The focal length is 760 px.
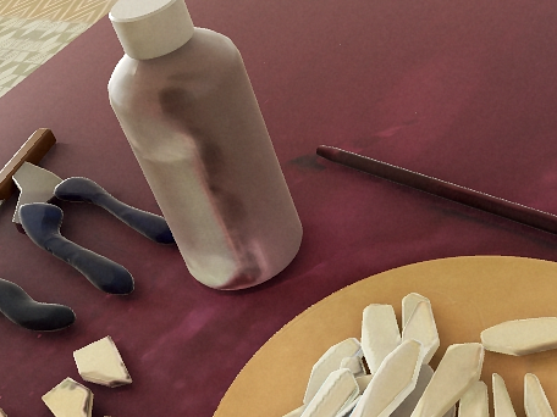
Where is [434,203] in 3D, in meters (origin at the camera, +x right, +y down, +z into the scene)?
(0.079, -0.003, 0.384)

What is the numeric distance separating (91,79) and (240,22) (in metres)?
0.127

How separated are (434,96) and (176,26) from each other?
20.4 centimetres

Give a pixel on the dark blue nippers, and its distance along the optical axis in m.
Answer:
(21, 307), 0.386 m

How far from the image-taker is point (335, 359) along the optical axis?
1.024 feet

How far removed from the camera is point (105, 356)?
1.161ft

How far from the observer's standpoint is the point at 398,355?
287 millimetres

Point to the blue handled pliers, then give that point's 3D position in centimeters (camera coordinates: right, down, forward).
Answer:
[47,221], at (-13.4, 0.7, 44.1)

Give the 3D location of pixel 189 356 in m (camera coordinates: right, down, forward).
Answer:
(-0.041, 0.068, 0.348)

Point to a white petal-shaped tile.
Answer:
(398, 382)

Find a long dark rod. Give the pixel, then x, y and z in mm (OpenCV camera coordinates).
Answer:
(522,215), at (112, 3, 347)

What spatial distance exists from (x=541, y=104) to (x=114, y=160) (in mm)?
268

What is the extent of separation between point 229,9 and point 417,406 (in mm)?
448

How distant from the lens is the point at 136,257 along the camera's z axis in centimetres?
41.6

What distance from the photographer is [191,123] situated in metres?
0.310

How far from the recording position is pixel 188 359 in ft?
1.139

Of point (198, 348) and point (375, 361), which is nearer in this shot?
point (375, 361)

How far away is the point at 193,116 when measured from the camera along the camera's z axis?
309mm

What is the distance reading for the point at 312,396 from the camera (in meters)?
0.301

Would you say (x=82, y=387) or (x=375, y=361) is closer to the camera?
(x=375, y=361)

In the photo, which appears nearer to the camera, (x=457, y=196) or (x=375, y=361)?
(x=375, y=361)
